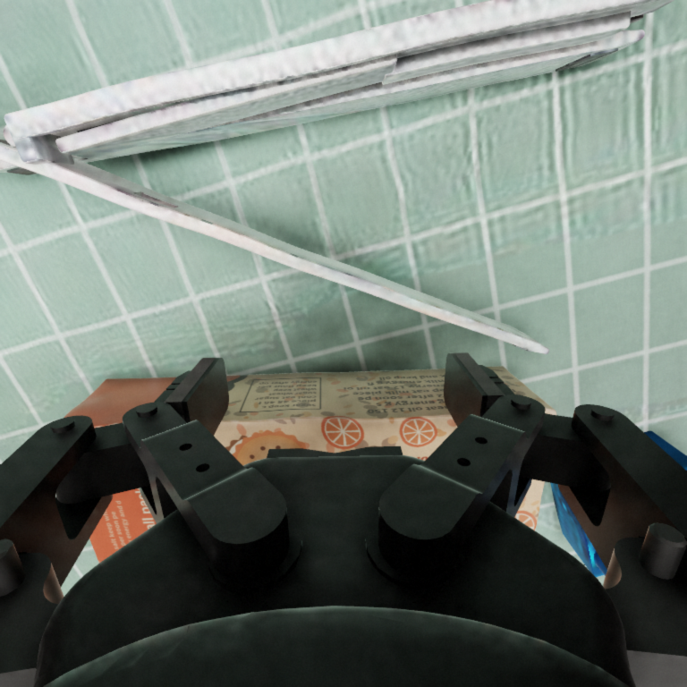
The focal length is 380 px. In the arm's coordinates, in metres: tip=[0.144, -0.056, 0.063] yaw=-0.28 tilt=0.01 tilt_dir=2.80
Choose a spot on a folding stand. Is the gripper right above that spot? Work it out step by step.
Folding stand: at (522, 39)
Spot straight below the gripper: (337, 329)
Error right in the picture ≈ 0.065 m
Error up in the picture ≈ 0.114 m
Picture right, in the arm's axes = (cos(yaw), sin(yaw)) = (cos(-0.28), sin(-0.28)) = (0.961, -0.276)
Picture up, in the arm's axes = (-sin(yaw), cos(yaw)) = (0.276, 0.961)
Move = error right · picture right + error up · picture up = 0.065 · (0.961, -0.276) + 0.114 · (0.276, 0.961) = (0.094, 0.092) m
New position = tip + move = (0.144, -0.056) + (0.094, 0.092) = (0.238, 0.036) m
Length of the move = √(0.094² + 0.092²) = 0.132 m
Lined up (within 0.02 m)? 0.132 ≥ 0.02, so no
